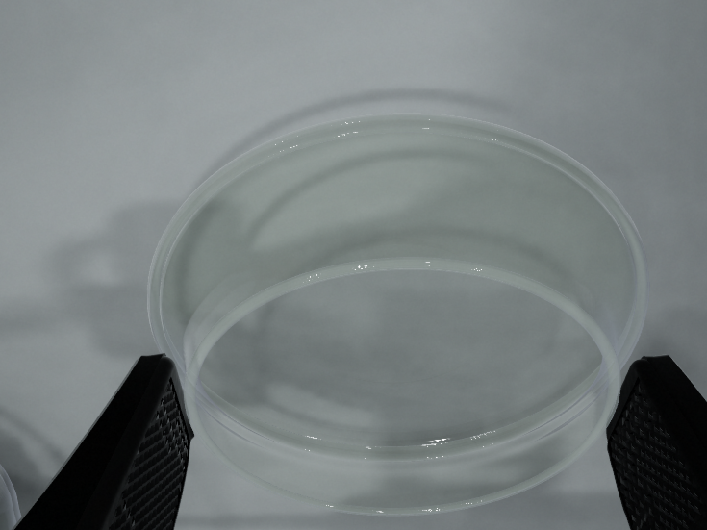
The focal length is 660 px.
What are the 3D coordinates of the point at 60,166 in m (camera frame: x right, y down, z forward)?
(-0.048, -0.016, 0.109)

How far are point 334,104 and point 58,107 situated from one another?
0.139 feet

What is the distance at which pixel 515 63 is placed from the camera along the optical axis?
96mm

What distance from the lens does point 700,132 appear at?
0.10 meters

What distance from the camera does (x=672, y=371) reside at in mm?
101

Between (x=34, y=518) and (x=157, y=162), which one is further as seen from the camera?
(x=157, y=162)

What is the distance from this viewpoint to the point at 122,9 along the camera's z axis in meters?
0.09

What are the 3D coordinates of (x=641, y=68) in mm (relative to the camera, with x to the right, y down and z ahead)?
(43, -29, 96)

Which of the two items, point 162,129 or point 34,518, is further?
point 162,129

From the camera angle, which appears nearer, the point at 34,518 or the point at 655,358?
the point at 34,518

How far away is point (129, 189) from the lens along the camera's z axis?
112 millimetres

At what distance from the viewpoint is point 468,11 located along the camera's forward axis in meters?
0.09

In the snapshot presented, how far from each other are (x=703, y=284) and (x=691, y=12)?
0.06m

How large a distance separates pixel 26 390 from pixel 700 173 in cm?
14.4

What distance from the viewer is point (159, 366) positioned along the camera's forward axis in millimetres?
103

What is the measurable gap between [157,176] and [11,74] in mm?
26

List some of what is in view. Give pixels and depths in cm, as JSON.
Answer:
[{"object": "clear shallow disc", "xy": [328, 327], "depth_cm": 12.6}]

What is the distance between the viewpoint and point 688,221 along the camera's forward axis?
0.378 feet
